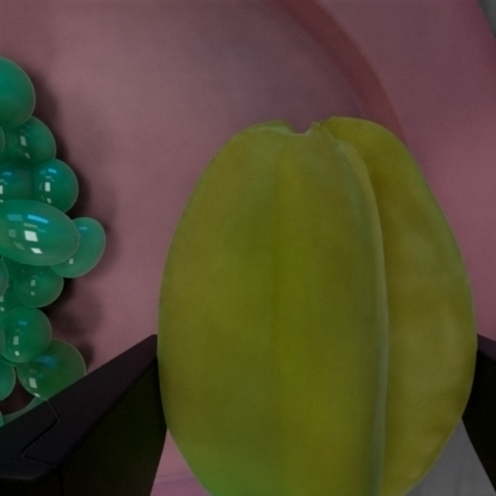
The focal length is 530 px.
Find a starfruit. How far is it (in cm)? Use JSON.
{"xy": [274, 253], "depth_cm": 8.5}
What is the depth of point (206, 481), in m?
0.106
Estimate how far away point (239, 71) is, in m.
0.150
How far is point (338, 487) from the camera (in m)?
0.089
